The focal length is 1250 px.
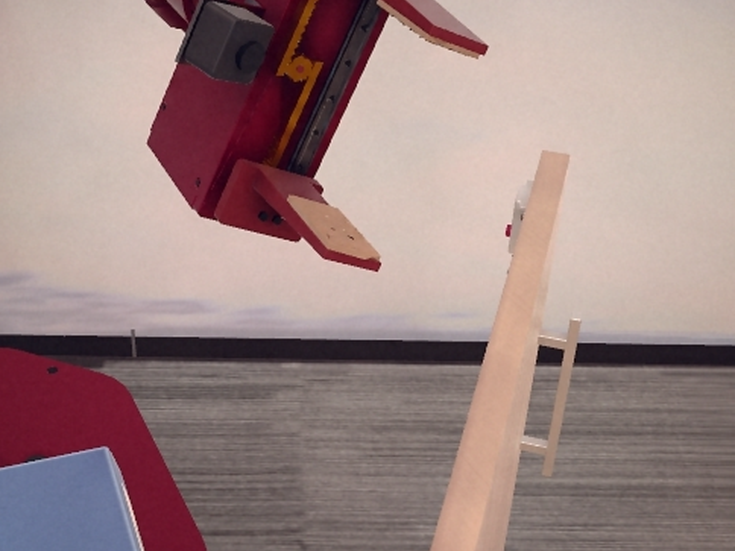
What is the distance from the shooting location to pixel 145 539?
1320 millimetres

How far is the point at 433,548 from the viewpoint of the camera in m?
0.518

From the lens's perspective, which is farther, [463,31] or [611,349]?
[611,349]

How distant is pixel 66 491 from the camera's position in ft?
1.478

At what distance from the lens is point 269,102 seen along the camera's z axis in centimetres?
48.3

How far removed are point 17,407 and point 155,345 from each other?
466 millimetres

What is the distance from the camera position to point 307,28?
47.5cm

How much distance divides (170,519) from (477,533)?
0.873 meters

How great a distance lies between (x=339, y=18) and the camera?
1.568 feet

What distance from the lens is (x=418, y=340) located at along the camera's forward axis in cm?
195.2

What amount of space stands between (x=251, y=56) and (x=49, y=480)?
0.560ft

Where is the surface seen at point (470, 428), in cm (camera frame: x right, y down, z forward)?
(4.7, 7.0, 57.8)

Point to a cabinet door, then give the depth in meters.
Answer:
[535, 213], 0.731 meters

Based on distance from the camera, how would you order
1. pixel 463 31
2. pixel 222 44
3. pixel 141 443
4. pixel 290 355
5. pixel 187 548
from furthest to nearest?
1. pixel 290 355
2. pixel 141 443
3. pixel 187 548
4. pixel 222 44
5. pixel 463 31

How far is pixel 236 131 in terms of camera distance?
48.3cm

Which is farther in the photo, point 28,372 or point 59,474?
point 28,372

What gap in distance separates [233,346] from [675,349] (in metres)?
0.690

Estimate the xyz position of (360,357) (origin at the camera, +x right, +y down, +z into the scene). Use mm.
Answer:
(-11, 128, 1963)
